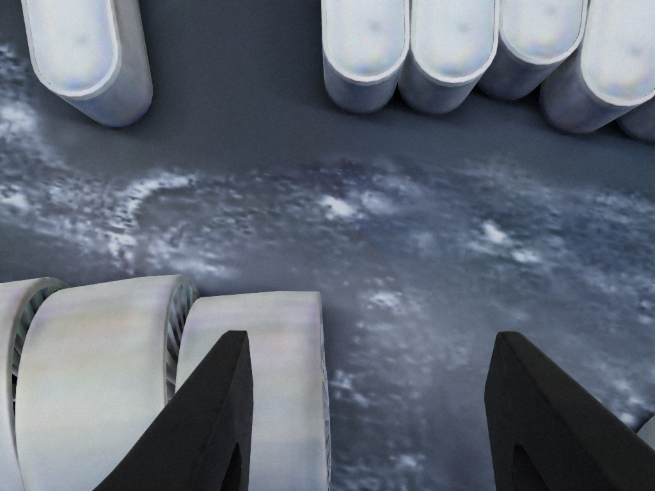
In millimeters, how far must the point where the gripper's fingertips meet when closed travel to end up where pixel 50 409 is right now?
80

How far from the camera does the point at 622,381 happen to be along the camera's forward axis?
0.199 metres

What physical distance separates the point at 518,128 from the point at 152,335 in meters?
0.138

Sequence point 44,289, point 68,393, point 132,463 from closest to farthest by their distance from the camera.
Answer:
point 132,463 → point 68,393 → point 44,289

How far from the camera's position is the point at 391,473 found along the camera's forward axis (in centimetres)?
19.6

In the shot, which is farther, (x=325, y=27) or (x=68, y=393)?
(x=325, y=27)

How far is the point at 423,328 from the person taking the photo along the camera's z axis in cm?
20.2

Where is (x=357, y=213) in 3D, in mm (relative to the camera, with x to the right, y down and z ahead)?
(10, -10, 208)

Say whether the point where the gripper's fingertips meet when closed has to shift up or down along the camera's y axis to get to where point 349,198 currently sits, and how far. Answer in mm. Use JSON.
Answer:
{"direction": "up", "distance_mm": 32}

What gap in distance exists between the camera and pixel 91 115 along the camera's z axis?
0.197m

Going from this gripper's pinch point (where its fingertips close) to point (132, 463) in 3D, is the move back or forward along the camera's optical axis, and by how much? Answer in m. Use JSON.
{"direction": "back", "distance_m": 0.035}

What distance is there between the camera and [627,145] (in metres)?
0.210

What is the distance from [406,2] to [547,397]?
135mm

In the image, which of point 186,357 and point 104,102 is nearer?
point 186,357

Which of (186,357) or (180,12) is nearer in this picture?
(186,357)

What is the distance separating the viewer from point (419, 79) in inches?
7.21

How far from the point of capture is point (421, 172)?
0.209m

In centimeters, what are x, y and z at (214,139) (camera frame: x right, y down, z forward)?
(-3.8, -3.6, 21.2)

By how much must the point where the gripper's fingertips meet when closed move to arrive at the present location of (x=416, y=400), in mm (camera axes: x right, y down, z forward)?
(22, 32, 106)

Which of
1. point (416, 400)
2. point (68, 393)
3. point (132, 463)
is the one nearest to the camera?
point (132, 463)

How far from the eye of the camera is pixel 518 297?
0.203m

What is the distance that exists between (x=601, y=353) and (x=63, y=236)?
7.00 inches

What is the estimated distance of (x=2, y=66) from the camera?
21.6 centimetres

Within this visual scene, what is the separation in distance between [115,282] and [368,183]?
88 millimetres

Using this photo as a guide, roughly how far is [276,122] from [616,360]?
134 millimetres

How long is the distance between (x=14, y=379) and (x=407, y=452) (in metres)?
0.115

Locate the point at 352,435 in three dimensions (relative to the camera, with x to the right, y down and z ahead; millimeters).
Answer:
(8, 60, 198)
